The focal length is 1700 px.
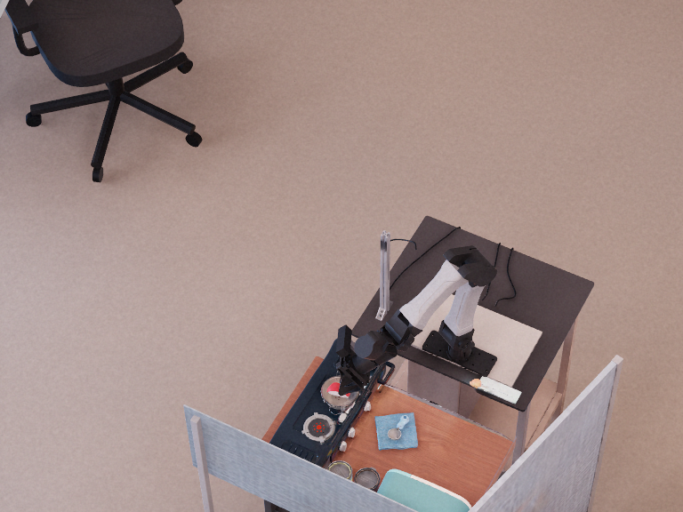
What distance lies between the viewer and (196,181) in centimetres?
596.5

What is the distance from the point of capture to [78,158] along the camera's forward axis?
19.809 ft

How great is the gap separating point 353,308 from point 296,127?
2.719ft

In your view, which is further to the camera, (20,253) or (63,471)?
(20,253)

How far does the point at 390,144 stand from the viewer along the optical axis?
238.56 inches

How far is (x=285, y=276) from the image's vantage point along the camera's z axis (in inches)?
224.74

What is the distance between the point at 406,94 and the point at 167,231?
1043 millimetres

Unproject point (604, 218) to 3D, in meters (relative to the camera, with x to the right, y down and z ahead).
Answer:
(0.901, -0.130, 5.842)

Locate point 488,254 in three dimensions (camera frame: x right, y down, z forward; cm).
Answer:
(41.9, -0.4, 485.4)

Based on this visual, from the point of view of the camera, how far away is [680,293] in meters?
5.642

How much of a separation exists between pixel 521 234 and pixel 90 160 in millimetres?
1542

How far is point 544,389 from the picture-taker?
5208 mm

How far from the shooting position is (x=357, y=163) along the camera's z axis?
19.712 feet

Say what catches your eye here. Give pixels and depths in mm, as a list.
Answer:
- blue rag [381,421]: 4500 mm

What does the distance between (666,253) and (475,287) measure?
1.581m

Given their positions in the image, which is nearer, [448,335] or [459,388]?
[448,335]

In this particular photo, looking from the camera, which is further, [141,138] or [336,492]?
[141,138]

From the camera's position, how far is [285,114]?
6154 millimetres
